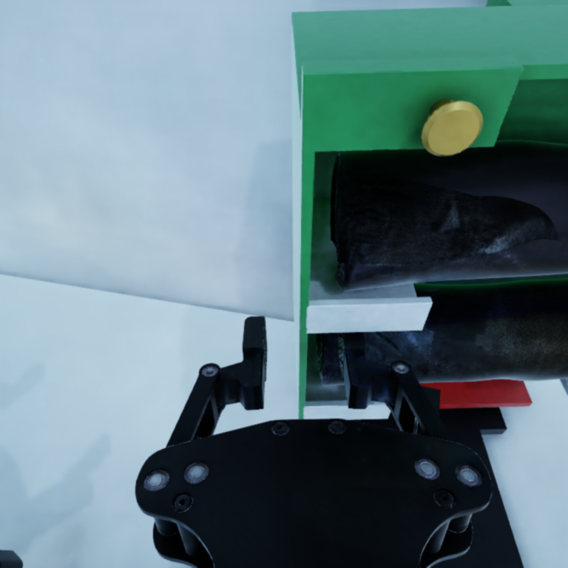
**What's the distance to the spot at pixel [169, 26] from the camera position in cm?**
23.1 centimeters.

**What's the distance to the spot at pixel [69, 373] from the camera position in cm?**
36.8 centimeters.

**What's the distance to the spot at pixel [501, 301] from the camera position in cm?**
19.8 centimeters.

**What's the distance to the spot at pixel [497, 296] from the camera position in cm?**
20.0 centimeters.

**What's the distance to the spot at pixel [417, 89] from the camera position in cm?**
9.0 centimeters.

**What's the distance to the spot at pixel [494, 115] from the camera position in cm?**
9.4 centimeters.

